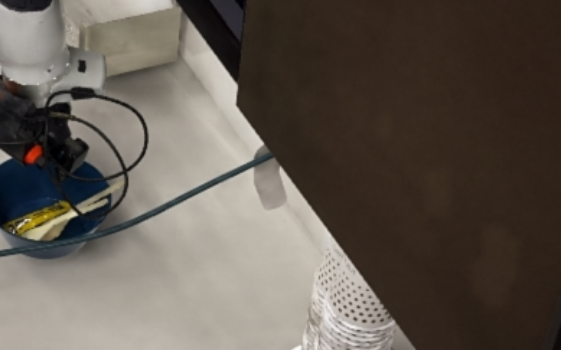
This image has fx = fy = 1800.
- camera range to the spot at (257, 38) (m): 1.7
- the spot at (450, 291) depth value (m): 1.5
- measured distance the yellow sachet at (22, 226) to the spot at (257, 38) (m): 0.8
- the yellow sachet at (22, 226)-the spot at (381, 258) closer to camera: spot at (381, 258)
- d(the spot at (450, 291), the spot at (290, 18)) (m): 0.3
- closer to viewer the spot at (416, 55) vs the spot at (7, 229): spot at (416, 55)
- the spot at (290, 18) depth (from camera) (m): 1.6
